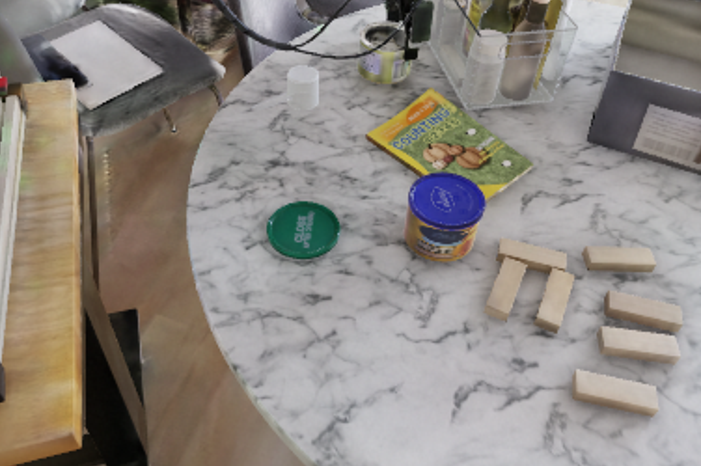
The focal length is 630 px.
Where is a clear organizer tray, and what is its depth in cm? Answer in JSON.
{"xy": [465, 69], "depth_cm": 91.5}
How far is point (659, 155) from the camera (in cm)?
86.0
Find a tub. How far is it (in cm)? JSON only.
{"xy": [422, 243], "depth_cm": 71.3}
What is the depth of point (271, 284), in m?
0.694
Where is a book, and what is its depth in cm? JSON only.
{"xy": [418, 138], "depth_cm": 86.8}
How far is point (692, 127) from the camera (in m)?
0.816
